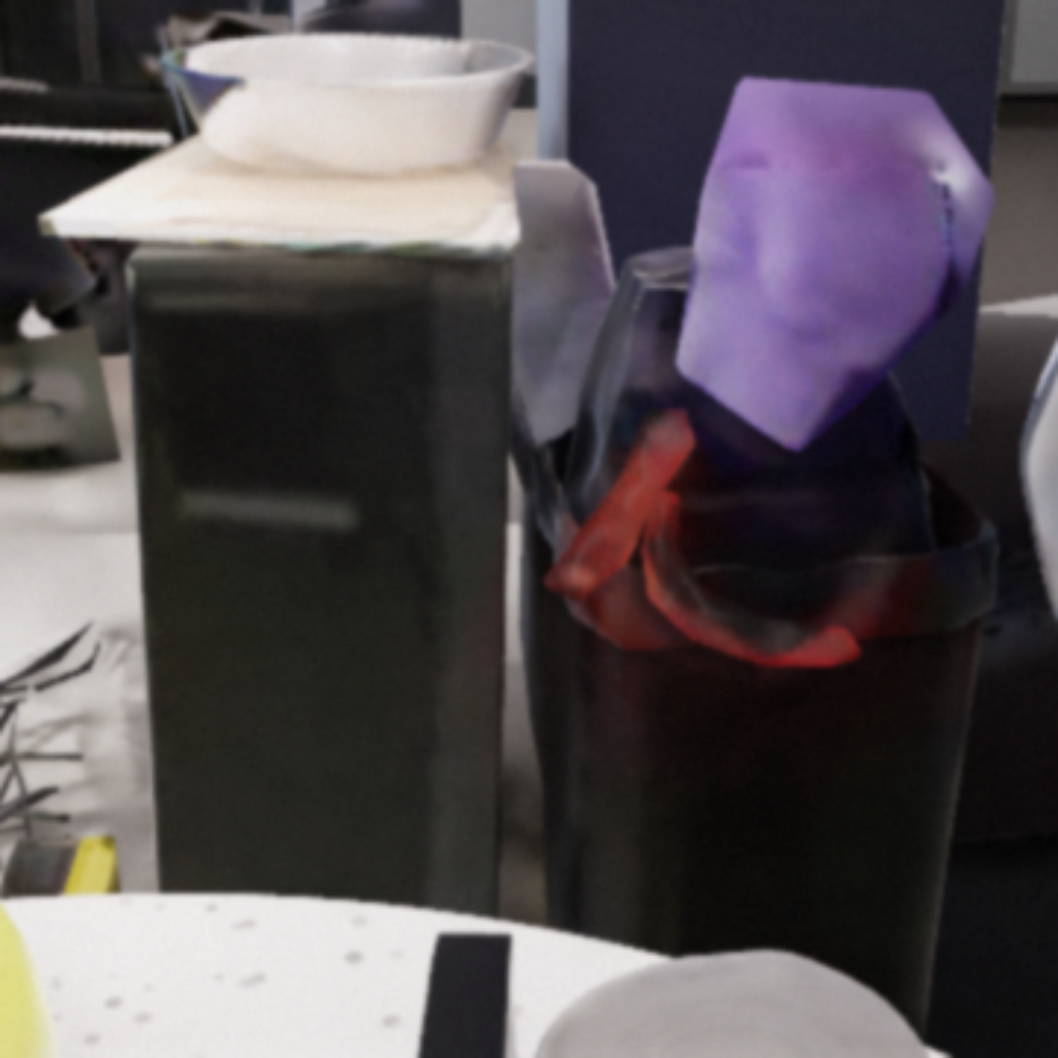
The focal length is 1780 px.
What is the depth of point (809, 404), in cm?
84.2
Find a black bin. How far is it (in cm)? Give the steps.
Location: (718, 518)
Edges: (543, 539), (996, 571)
Span in the image = sqrt((996 - 543)**2 + (571 - 539)**2) = 454 px
True span ~ 22.6 cm
Distance = focal length * true span / span in the image = 1780 * 22.6 / 454 = 88.6 cm
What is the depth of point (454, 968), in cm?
14.9
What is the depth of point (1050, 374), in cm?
67.6
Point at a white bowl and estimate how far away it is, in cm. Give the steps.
Location: (365, 104)
Edges: (185, 101), (513, 101)
Span in the image = 513 - 185 = 328 px
True span ~ 19.2 cm
Distance = focal length * true span / span in the image = 1780 * 19.2 / 328 = 104.2 cm
